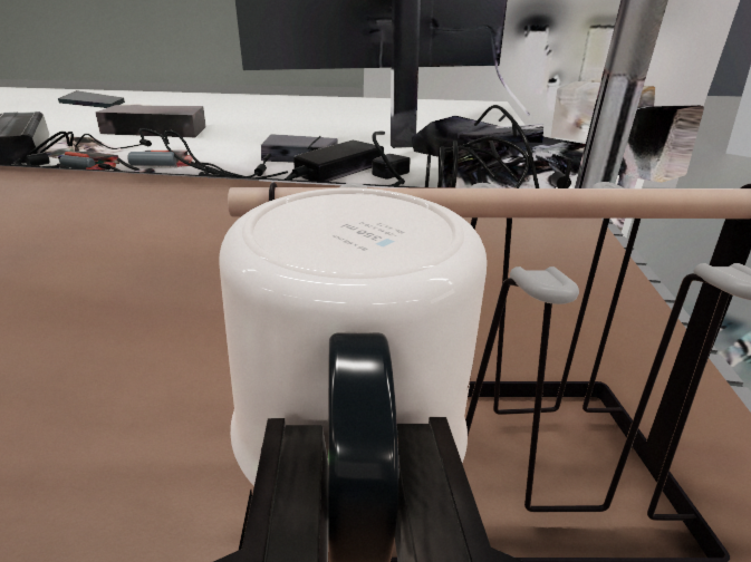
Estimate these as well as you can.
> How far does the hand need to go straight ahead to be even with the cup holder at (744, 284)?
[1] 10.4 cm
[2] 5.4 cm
[2] 5.4 cm
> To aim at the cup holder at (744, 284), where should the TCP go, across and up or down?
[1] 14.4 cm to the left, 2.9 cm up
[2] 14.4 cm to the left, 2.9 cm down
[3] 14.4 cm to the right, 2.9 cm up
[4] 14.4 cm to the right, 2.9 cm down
[3] 14.4 cm to the right, 2.9 cm up
